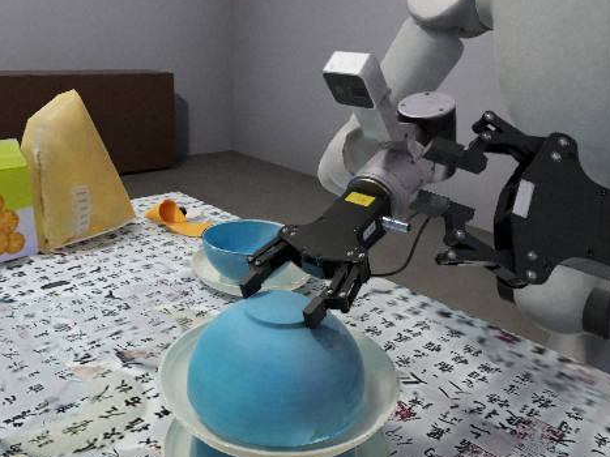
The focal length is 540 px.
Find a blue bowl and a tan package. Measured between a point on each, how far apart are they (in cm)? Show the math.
Blue bowl: pixel (284, 400), depth: about 38.4 cm
Tan package: pixel (85, 208), depth: about 94.2 cm
Gap in the image plane: about 36.1 cm
Depth gap = 94.2 - 38.4 = 55.8 cm
Distance = sqrt(gap in the image plane^2 + depth gap^2) = sqrt(36.1^2 + 55.8^2) = 66.5 cm
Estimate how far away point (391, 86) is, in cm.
82.2
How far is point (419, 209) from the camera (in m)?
0.31
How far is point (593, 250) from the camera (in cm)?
29.0
